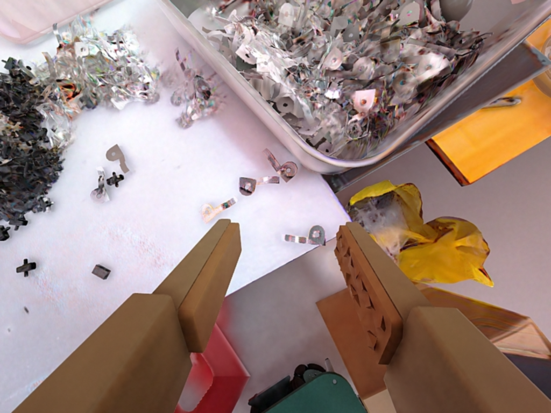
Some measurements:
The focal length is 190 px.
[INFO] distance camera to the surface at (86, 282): 11.7 cm
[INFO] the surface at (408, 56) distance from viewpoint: 10.3 cm
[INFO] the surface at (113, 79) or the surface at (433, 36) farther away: the surface at (113, 79)
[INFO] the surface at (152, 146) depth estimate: 13.1 cm
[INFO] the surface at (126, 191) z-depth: 12.6 cm
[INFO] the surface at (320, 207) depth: 11.5 cm
